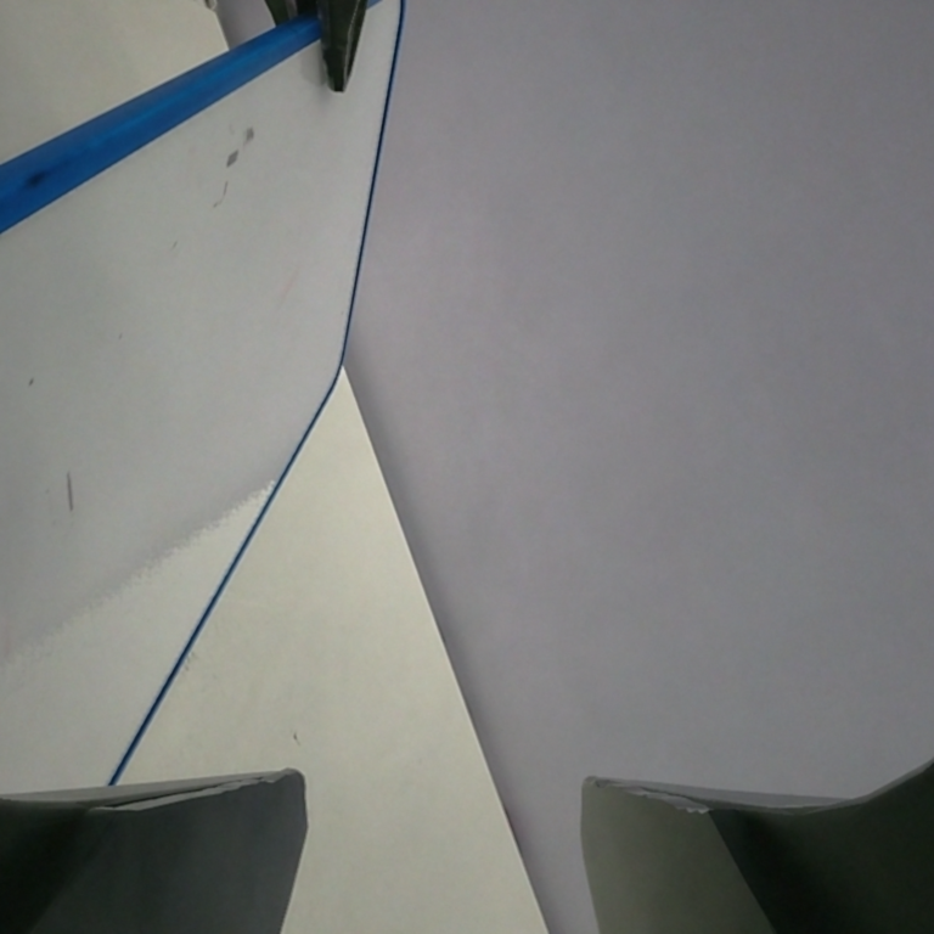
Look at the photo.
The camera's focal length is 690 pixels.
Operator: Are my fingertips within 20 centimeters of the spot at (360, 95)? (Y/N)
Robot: N
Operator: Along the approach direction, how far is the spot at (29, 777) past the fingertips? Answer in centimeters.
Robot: 4.7 centimeters or so.
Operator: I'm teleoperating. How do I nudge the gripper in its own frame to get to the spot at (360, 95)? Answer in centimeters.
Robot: Move the gripper 3.7 centimeters left, 12.8 centimeters up and 21.1 centimeters forward.
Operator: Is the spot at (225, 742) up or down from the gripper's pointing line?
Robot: In the end effector's frame, pointing straight at the spot at (225, 742) requires the gripper to move down.
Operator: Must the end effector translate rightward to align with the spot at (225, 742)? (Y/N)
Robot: N
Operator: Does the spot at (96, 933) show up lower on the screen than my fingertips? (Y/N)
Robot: Y.
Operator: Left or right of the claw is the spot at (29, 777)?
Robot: Left, I think.
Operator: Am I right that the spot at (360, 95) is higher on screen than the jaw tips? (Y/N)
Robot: Y.
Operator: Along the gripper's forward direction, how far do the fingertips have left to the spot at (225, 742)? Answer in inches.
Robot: 9.5 inches in the pointing direction.
